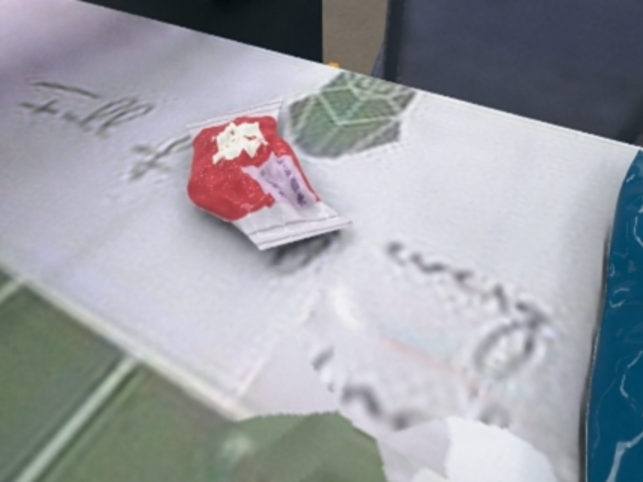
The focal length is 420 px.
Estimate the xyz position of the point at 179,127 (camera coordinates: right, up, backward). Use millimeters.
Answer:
(-59, 47, -170)

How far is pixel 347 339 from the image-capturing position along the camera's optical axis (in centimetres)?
10.9

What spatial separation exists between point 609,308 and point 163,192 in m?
0.14

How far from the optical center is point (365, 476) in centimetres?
9.0

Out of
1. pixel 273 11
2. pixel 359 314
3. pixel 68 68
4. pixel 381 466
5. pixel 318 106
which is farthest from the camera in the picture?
pixel 273 11

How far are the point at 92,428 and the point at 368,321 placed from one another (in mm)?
70

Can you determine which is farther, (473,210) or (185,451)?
(473,210)

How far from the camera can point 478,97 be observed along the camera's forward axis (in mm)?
319

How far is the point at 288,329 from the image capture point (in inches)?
4.39

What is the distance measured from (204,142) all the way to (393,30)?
234mm

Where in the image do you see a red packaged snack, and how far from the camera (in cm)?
(264, 166), 13.6 cm

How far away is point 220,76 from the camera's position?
19.6 cm

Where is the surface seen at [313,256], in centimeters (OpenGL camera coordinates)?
(-0.2, -0.5, -12.7)

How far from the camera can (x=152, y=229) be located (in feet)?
0.44

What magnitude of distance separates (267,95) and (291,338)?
11.8 cm

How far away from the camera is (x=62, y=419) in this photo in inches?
3.85

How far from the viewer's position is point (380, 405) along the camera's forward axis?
0.10 m
